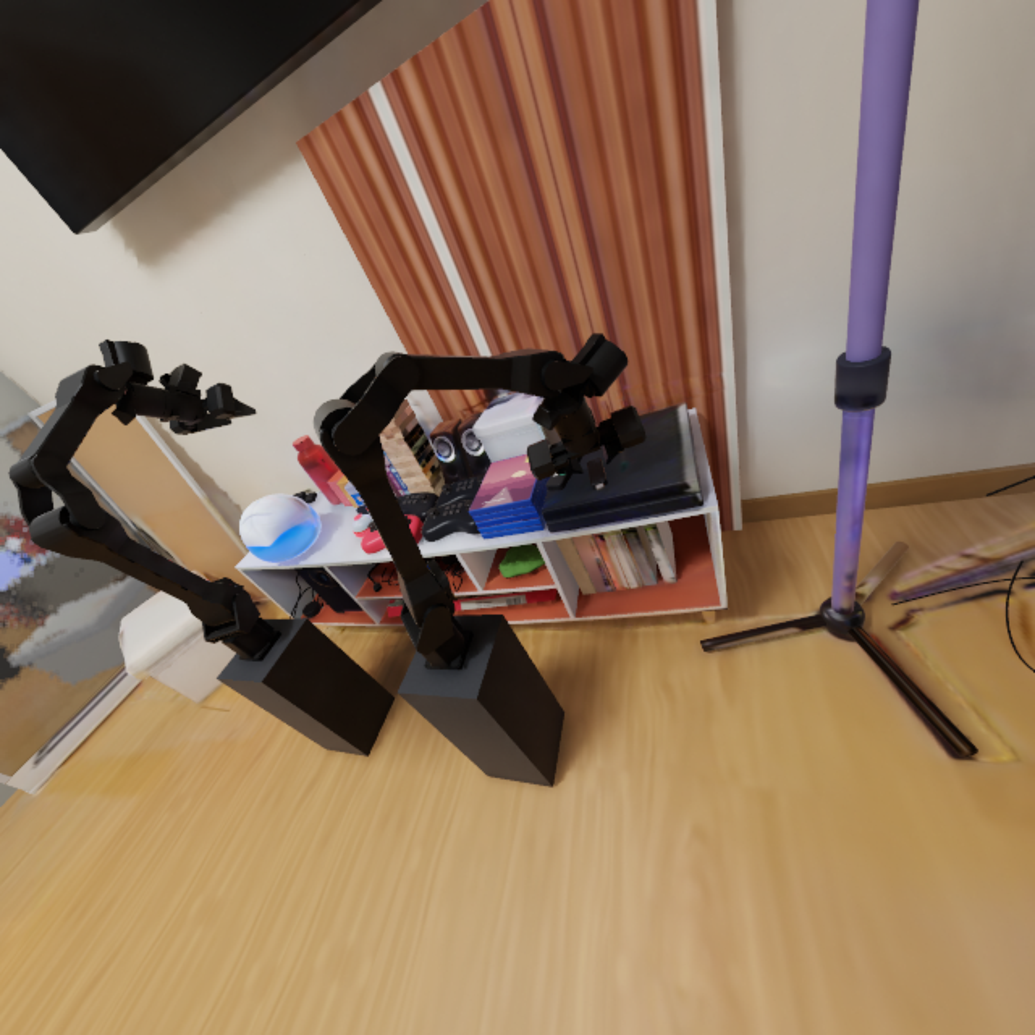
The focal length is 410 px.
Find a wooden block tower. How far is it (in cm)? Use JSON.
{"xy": [406, 460], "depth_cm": 97.4}
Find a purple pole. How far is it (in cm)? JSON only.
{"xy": [882, 172], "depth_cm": 38.2}
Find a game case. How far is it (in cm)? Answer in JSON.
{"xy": [516, 479], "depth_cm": 80.3}
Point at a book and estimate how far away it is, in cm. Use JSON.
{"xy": [581, 542], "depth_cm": 82.9}
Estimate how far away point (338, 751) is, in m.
0.986
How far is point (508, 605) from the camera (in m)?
1.010
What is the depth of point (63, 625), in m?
1.384
